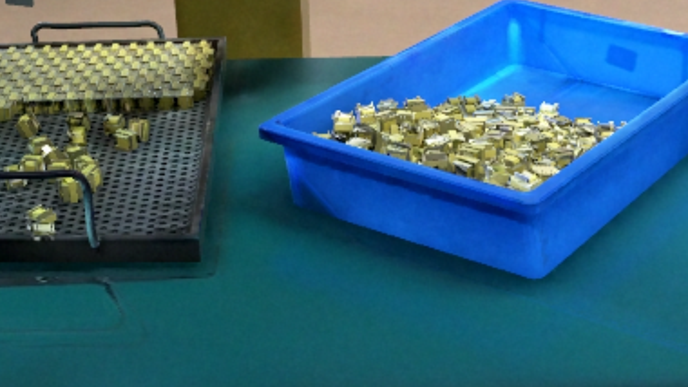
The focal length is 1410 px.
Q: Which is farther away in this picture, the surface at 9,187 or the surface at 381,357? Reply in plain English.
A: Of the surface at 9,187 and the surface at 381,357, the one with the larger depth is the surface at 9,187.
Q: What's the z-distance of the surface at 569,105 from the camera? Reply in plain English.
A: The camera is separated from the surface at 569,105 by 49.1 inches.
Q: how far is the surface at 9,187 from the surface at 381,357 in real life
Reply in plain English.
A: As the crow flies, the surface at 381,357 to the surface at 9,187 is 14.7 inches.
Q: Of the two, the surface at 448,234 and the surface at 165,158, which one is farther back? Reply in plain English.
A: For the surface at 448,234 versus the surface at 165,158, the deeper object is the surface at 165,158.
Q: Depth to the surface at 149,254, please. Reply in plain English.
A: From where the picture was taken, the surface at 149,254 is about 39.8 inches away.
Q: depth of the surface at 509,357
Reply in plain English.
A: By my estimate, the surface at 509,357 is 35.1 inches from the camera.
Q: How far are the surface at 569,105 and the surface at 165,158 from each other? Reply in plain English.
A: Between the surface at 569,105 and the surface at 165,158, the distance is 14.1 inches.
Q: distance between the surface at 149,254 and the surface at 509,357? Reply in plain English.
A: The actual distance between the surface at 149,254 and the surface at 509,357 is close to 11.0 inches.
